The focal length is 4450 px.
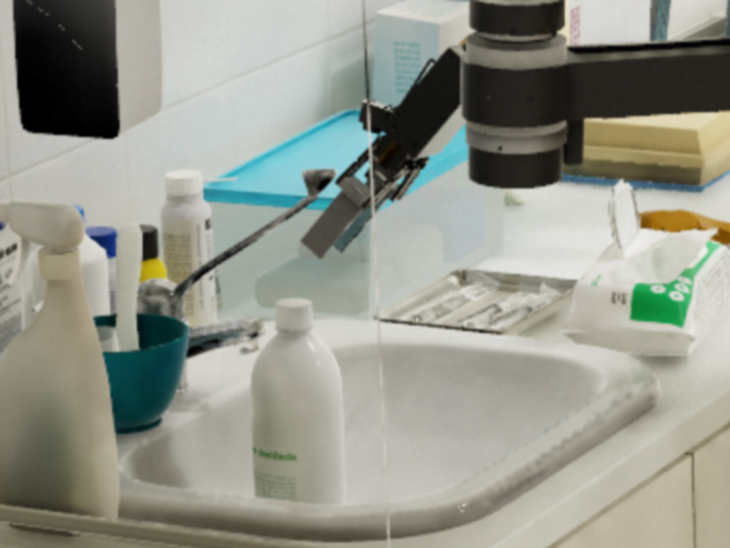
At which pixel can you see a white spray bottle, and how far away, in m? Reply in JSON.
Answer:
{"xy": [37, 470], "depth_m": 3.675}

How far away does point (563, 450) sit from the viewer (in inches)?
150.15

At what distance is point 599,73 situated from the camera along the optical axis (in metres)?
3.42

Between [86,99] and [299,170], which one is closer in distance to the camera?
[86,99]

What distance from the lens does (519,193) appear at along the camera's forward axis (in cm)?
473.4

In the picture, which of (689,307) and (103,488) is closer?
(103,488)

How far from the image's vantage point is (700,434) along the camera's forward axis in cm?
396.1

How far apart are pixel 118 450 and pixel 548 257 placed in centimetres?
75.2

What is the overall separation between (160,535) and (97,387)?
135 mm

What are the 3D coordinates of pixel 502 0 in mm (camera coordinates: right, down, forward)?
(105, -209, 3400)

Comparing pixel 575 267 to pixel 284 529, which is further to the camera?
pixel 575 267

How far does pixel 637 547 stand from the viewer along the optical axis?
3.86 metres

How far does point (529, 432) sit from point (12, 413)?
0.60m

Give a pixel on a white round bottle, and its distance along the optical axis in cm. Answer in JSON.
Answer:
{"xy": [301, 402], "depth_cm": 386.7}

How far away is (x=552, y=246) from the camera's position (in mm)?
4517

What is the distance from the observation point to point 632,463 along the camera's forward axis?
151.06 inches

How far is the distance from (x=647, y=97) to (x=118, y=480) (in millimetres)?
583

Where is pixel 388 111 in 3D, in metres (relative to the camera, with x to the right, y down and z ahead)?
(0.020, -0.140, 3.826)

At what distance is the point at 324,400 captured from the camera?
3.88 meters
